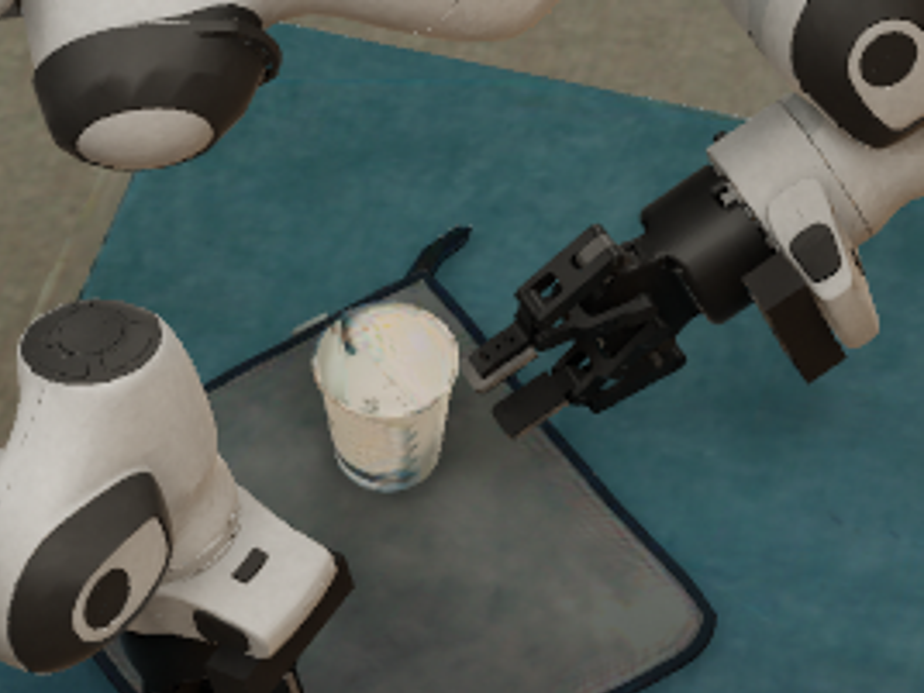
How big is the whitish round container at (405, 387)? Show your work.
Actual span ≈ 10.9 cm
Opposite edges: (386, 300), (386, 493)
Span in pixels = 493 - 300 = 193 px
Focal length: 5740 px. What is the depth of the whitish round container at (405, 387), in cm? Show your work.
Distance from the camera = focal length · actual span / span in pixels = 5740 · 10.9 / 193 = 324.2 cm
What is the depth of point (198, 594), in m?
2.84
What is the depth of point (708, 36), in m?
4.29
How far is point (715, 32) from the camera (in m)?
4.29
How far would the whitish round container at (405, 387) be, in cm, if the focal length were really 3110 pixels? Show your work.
Distance from the camera = focal length · actual span / span in pixels = 3110 · 10.9 / 193 = 175.6 cm
